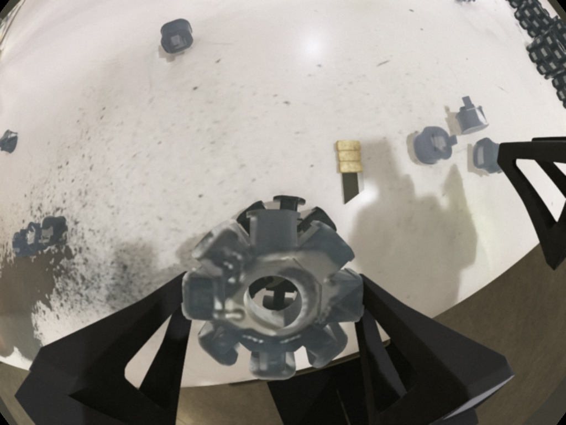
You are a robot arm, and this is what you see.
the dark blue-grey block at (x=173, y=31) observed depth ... 158 millimeters
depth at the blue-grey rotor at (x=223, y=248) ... 92 millimeters
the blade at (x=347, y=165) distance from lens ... 179 millimeters
